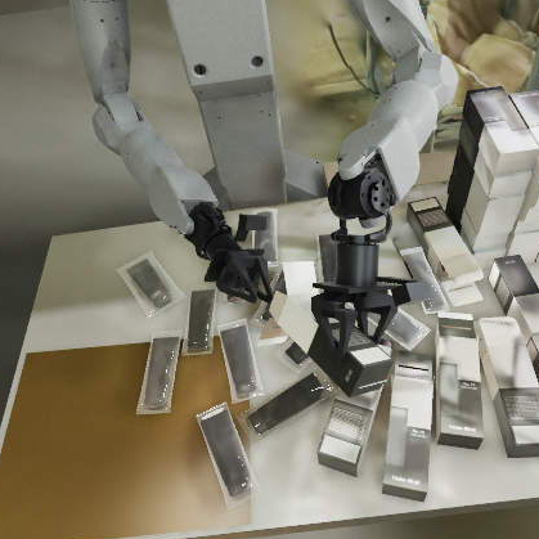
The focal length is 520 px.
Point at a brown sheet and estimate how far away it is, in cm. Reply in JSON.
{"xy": [73, 400], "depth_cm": 92.7}
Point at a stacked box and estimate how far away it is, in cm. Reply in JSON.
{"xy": [494, 205], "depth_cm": 90.2}
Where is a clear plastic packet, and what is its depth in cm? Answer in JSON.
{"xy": [202, 295], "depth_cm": 103.7}
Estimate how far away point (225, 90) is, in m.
1.150
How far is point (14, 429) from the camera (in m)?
0.902
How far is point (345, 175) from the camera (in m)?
0.666
